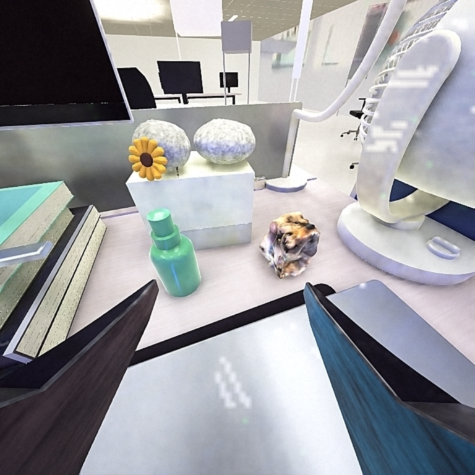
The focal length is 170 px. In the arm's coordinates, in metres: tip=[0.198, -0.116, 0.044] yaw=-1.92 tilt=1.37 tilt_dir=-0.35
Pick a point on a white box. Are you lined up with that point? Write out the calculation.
White box: at (235, 236)
Spot straight below the gripper: (233, 342)
Error right in the picture ≈ -0.004 m
Error up in the picture ≈ 0.151 m
Picture right, in the arm's axes = (cos(yaw), sin(yaw)) = (cos(-1.92), sin(-1.92)) = (-0.342, -0.940)
Picture up, in the arm's axes = (-sin(yaw), cos(yaw)) = (0.940, -0.342)
Move = error right × picture right + error up × picture up = -0.004 × (-0.342, -0.940) + 0.151 × (0.940, -0.342) = (0.143, -0.048) m
Target = tip + move = (0.198, -0.116) + (0.143, -0.048) = (0.341, -0.164) m
Distance to move = √(0.143² + (-0.048)²) = 0.151 m
Lined up (within 0.02 m)? 0.151 ≥ 0.02, so no
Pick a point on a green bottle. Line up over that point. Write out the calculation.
Green bottle: at (181, 280)
Spot straight below the gripper: (233, 342)
Error right in the picture ≈ -0.061 m
Error up in the picture ≈ 0.057 m
Picture right, in the arm's axes = (cos(yaw), sin(yaw)) = (cos(-1.92), sin(-1.92)) = (-0.342, -0.940)
Picture up, in the arm's axes = (-sin(yaw), cos(yaw)) = (0.940, -0.342)
Move = error right × picture right + error up × picture up = -0.061 × (-0.342, -0.940) + 0.057 × (0.940, -0.342) = (0.074, 0.038) m
Target = tip + move = (0.198, -0.116) + (0.074, 0.038) = (0.272, -0.078) m
Distance to move = √(0.074² + 0.038²) = 0.083 m
Lined up before the move (within 0.02 m)? 0.083 ≥ 0.02, so no
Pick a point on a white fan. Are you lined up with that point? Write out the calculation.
White fan: at (402, 132)
Spot straight below the gripper: (233, 342)
Error right in the picture ≈ 0.159 m
Error up in the picture ≈ 0.137 m
Picture right, in the arm's axes = (cos(yaw), sin(yaw)) = (cos(-1.92), sin(-1.92)) = (-0.342, -0.940)
Picture up, in the arm's axes = (-sin(yaw), cos(yaw)) = (0.940, -0.342)
Move = error right × picture right + error up × picture up = 0.159 × (-0.342, -0.940) + 0.137 × (0.940, -0.342) = (0.074, -0.196) m
Target = tip + move = (0.198, -0.116) + (0.074, -0.196) = (0.272, -0.312) m
Distance to move = √(0.074² + (-0.196)²) = 0.210 m
Lined up (within 0.02 m)? 0.210 ≥ 0.02, so no
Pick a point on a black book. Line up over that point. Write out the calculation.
Black book: at (33, 305)
Spot straight below the gripper: (233, 342)
Error right in the picture ≈ -0.191 m
Error up in the picture ≈ 0.018 m
Picture right, in the arm's axes = (cos(yaw), sin(yaw)) = (cos(-1.92), sin(-1.92)) = (-0.342, -0.940)
Picture up, in the arm's axes = (-sin(yaw), cos(yaw)) = (0.940, -0.342)
Move = error right × picture right + error up × picture up = -0.191 × (-0.342, -0.940) + 0.018 × (0.940, -0.342) = (0.082, 0.173) m
Target = tip + move = (0.198, -0.116) + (0.082, 0.173) = (0.280, 0.057) m
Distance to move = √(0.082² + 0.173²) = 0.191 m
Lined up before the move (within 0.02 m)? 0.191 ≥ 0.02, so no
